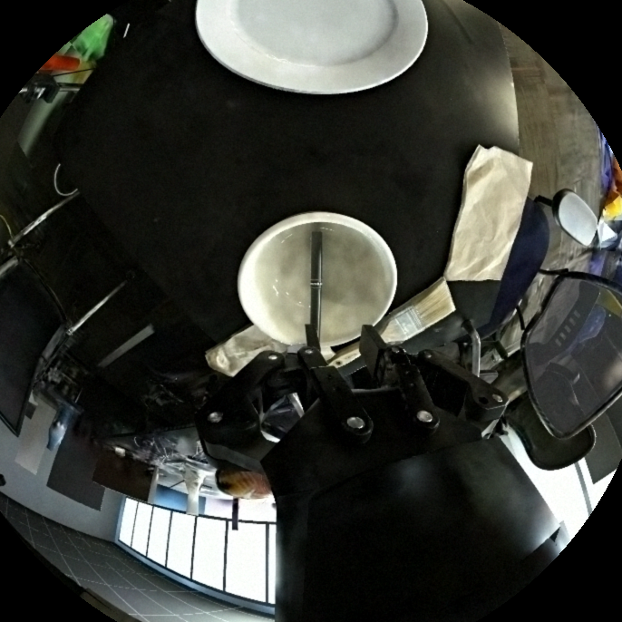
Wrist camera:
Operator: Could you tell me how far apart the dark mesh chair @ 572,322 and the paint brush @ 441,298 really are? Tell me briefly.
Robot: It comes to 28.7 inches.
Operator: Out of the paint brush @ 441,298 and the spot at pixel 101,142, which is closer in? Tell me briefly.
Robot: The spot at pixel 101,142, it seems.
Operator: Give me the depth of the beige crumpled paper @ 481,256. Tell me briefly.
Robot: The depth is 9.7 inches.
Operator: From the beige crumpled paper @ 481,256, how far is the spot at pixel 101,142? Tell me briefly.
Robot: Best guess: 17.2 inches.
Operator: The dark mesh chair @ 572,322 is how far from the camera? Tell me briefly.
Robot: Estimated at 18.7 inches.
